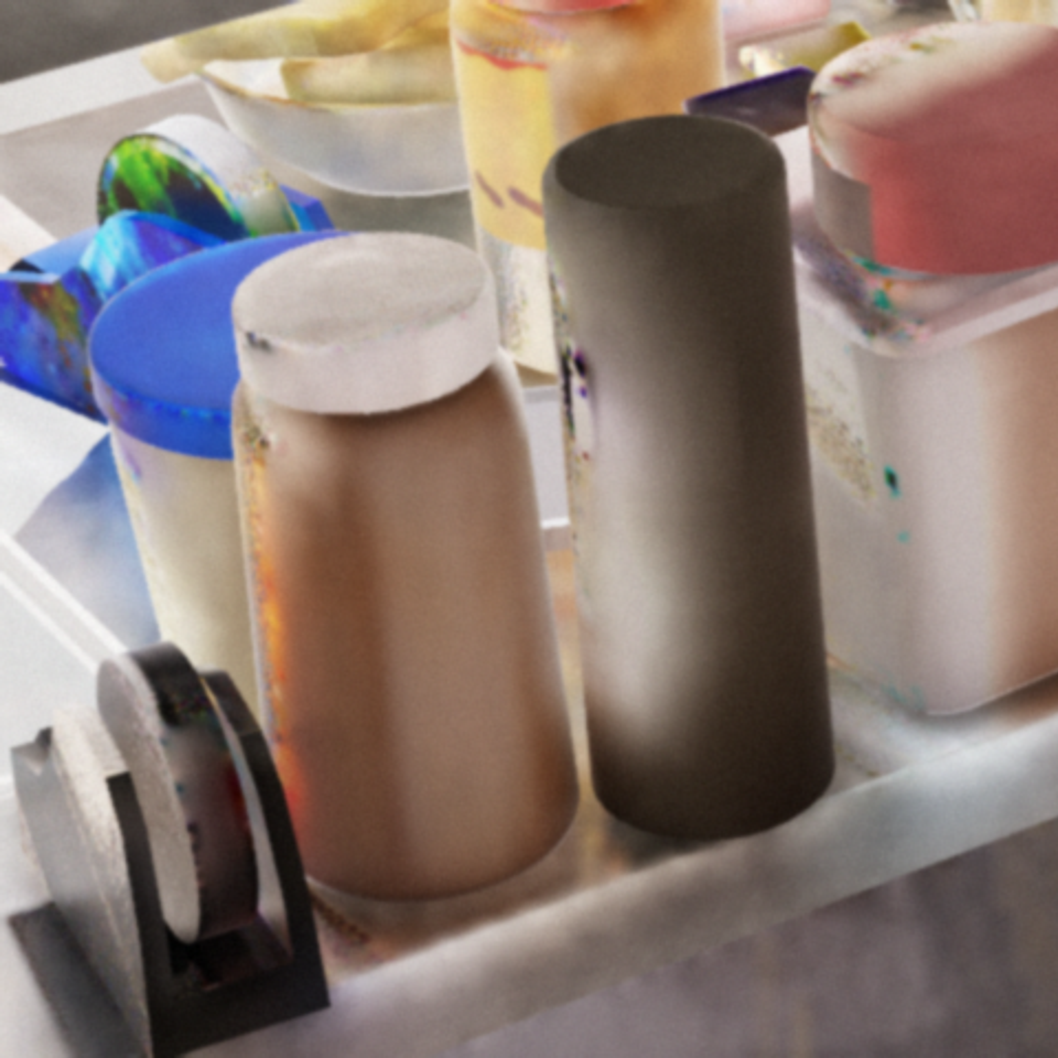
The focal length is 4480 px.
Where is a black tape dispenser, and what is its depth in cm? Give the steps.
Location: (111, 785)
Edge pixels: (101, 659), (224, 1040)
Apparent size = √((224 − 101)² + (1040 − 659)²) = 400 px
Real size ≈ 10.8 cm
Distance = focal length × real size ÷ apparent size = 4480 × 10.8 ÷ 400 = 121.0 cm
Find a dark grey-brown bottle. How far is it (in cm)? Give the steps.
Location: (710, 309)
Edge pixels: (658, 115), (718, 841)
Apparent size = √((718 − 658)² + (841 − 115)²) = 728 px
Real size ≈ 20.8 cm
Distance = focal length × real size ÷ apparent size = 4480 × 20.8 ÷ 728 = 128.0 cm
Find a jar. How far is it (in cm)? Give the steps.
Location: (371, 616)
Edge pixels: (253, 651), (552, 609)
Apparent size = √((552 − 253)² + (651 − 609)²) = 302 px
Real size ≈ 8.4 cm
Distance = focal length × real size ÷ apparent size = 4480 × 8.4 ÷ 302 = 124.6 cm
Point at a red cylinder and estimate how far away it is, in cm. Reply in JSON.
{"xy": [907, 131], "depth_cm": 123.6}
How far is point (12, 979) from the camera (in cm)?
124.4
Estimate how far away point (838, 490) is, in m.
1.31
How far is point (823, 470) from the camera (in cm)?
131.0
